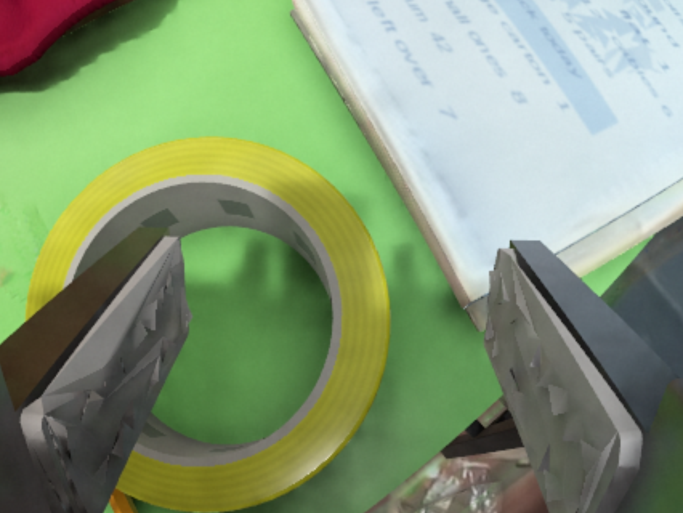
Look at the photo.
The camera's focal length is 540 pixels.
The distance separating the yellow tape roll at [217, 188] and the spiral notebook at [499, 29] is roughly 12.7 cm.
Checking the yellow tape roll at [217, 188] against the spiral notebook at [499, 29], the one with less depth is the yellow tape roll.
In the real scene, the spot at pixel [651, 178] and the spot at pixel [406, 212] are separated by 9.5 cm, point to point.
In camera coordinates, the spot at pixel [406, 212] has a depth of 19.7 cm.
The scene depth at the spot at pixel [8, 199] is 20.0 cm.
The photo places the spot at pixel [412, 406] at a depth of 18.0 cm.
